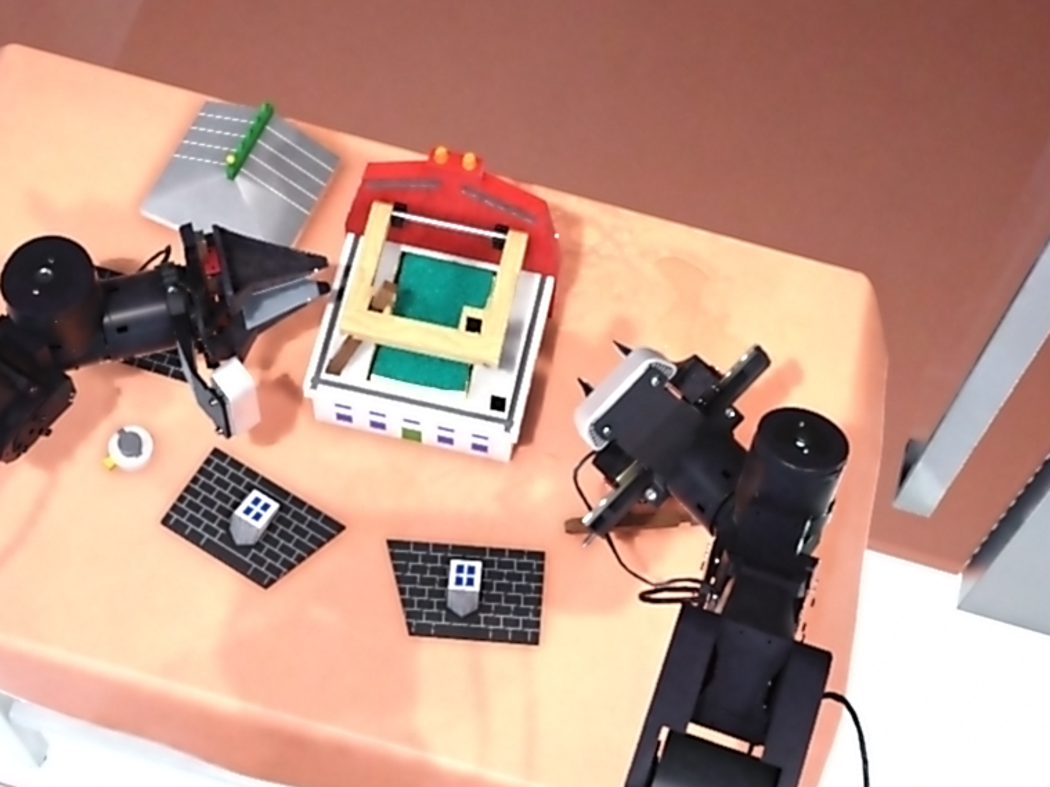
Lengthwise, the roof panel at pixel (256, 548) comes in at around 0.11 metres.
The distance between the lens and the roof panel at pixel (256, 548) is 1.55 metres.
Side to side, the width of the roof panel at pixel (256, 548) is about 0.07 metres.
